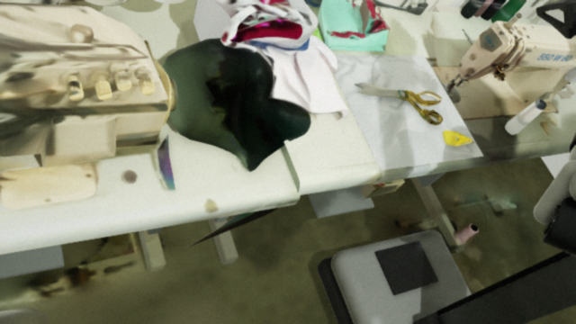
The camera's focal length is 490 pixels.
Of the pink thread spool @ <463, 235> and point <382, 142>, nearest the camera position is point <382, 142>.
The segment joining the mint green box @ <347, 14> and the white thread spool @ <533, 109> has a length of 53.0 cm.
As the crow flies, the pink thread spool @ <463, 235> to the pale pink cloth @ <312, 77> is 125.3 cm.
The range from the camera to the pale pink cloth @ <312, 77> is 103.8 cm.
